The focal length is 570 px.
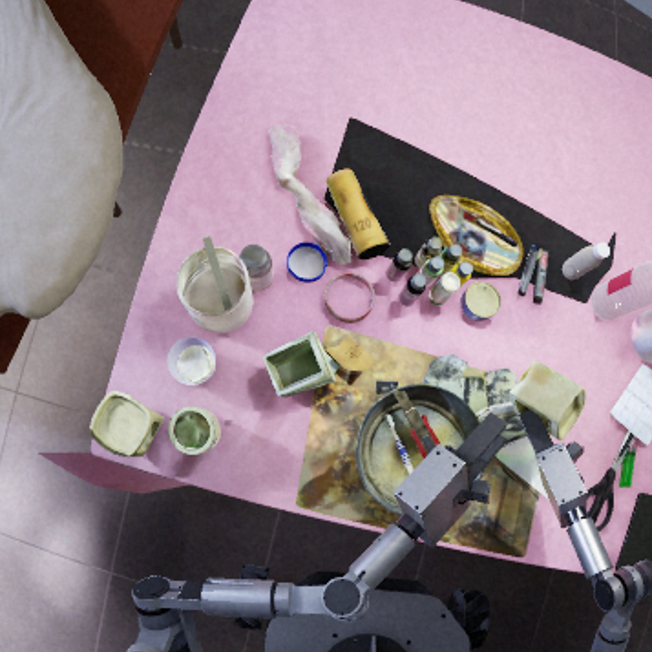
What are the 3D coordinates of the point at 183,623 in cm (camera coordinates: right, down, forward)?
(-20.4, 41.8, 71.0)

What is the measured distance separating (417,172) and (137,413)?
65.6cm

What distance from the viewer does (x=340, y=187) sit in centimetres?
96.5

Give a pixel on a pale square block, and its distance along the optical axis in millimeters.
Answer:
[563,397], 772 millimeters

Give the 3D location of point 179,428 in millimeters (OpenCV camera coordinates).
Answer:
(-241, 166, 903)

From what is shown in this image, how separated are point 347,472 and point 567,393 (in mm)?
374

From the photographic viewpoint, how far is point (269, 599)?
0.669m

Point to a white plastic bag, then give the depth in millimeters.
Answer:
(283,159), 990 millimeters

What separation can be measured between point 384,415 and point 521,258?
15.26 inches

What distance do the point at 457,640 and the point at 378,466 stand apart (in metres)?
0.692

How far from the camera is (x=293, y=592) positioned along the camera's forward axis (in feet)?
2.259

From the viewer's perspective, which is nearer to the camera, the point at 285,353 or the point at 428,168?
the point at 285,353

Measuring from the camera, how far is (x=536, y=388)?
0.801 meters

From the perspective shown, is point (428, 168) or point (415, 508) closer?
point (415, 508)

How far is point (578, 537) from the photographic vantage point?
700mm

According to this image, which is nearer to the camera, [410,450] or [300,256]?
[410,450]

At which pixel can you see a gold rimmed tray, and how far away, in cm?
(483, 247), 100.9 cm

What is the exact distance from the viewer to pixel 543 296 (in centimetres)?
98.6

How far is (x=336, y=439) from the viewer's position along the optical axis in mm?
922

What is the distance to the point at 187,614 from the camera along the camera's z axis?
0.717 m
